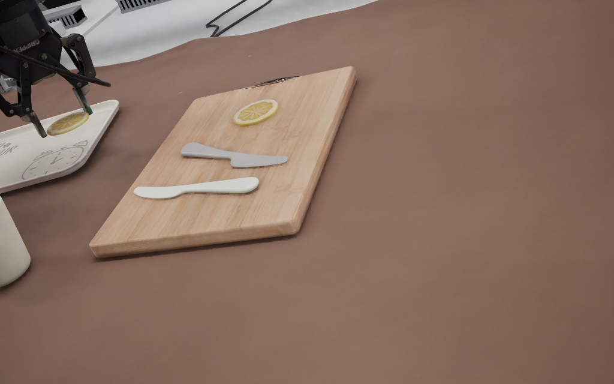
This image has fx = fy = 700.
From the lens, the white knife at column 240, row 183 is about 0.729 m away.
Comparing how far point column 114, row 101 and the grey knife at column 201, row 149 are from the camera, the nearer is the grey knife at column 201, row 149.
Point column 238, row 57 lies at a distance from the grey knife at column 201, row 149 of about 0.360 m.
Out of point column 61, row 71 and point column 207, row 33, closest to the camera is point column 61, row 71.
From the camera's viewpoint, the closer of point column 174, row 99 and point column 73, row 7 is point column 174, row 99.
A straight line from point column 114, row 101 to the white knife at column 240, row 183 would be 0.481 m long.
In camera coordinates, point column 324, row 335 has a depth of 0.540 m.
